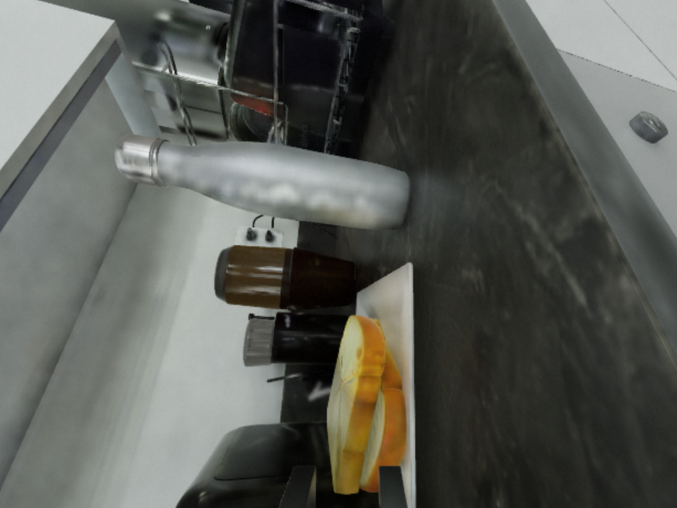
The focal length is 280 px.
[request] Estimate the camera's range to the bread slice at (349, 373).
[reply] It's 25.3 cm away.
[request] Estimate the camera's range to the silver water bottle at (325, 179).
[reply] It's 26.5 cm away.
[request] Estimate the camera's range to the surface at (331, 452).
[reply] It's 25.9 cm away.
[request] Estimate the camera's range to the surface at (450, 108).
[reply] It's 22.2 cm away.
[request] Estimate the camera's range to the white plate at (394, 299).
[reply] It's 26.4 cm away.
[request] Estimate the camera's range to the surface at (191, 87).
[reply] It's 74.8 cm away.
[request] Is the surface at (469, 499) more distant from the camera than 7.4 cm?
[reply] Yes
